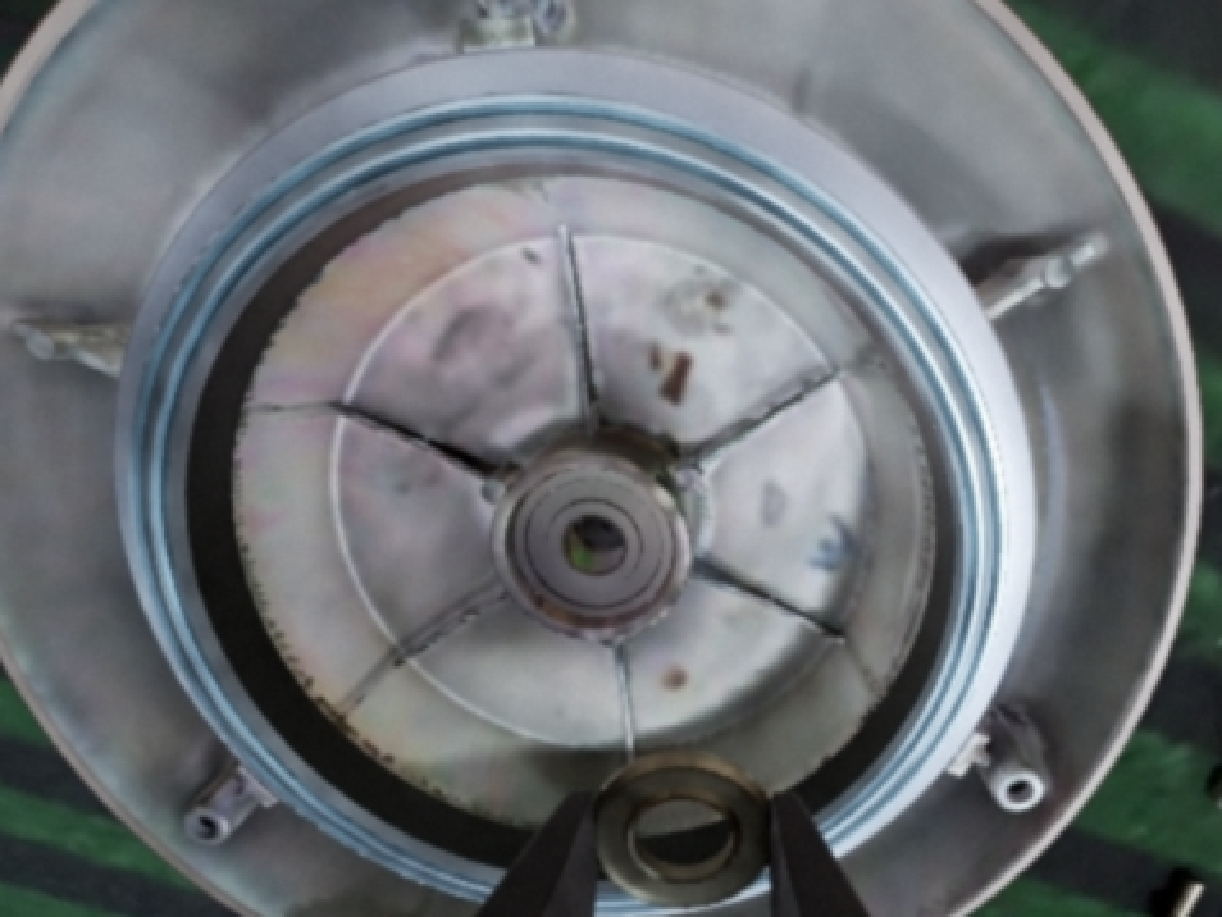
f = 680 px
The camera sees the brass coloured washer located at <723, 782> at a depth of 9 centimetres.
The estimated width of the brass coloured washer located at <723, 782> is 2 centimetres.
